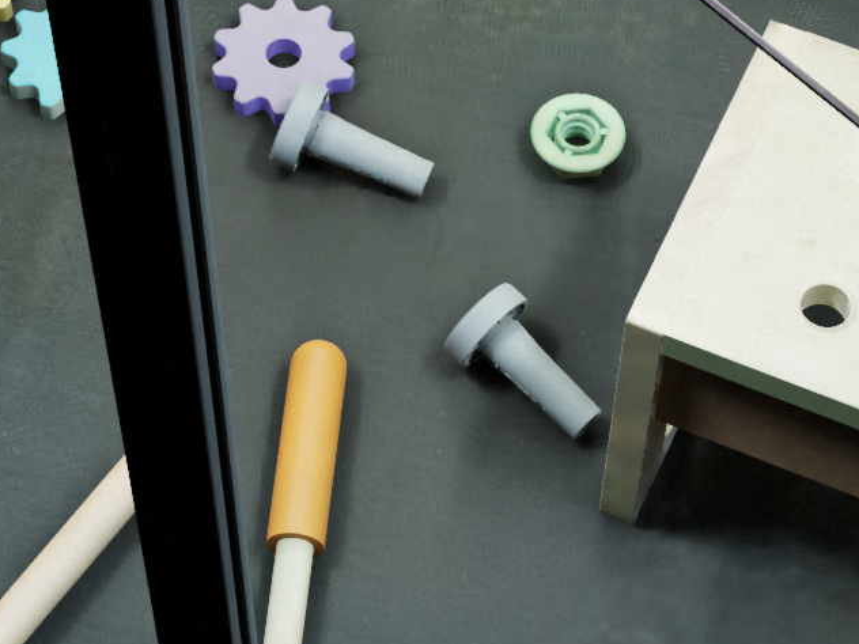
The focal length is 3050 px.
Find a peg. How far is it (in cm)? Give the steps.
Location: (307, 103)
Opposite edges: (284, 118), (428, 180)
Size in the image = √((428 − 284)² + (180 − 118)²) = 157 px
Real size ≈ 5.6 cm
Depth = focal length × real size / size in the image = 3050 × 5.6 / 157 = 108.8 cm
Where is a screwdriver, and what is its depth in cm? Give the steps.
Location: (311, 485)
Opposite edges: (266, 542), (324, 549)
Size in the image = √((324 − 266)² + (549 − 542)²) = 58 px
Real size ≈ 2.0 cm
Depth = focal length × real size / size in the image = 3050 × 2.0 / 58 = 105.2 cm
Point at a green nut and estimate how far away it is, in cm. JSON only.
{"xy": [553, 129], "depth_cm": 111.9}
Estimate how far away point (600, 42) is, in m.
1.149
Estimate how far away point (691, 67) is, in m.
1.144
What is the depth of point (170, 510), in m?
0.709
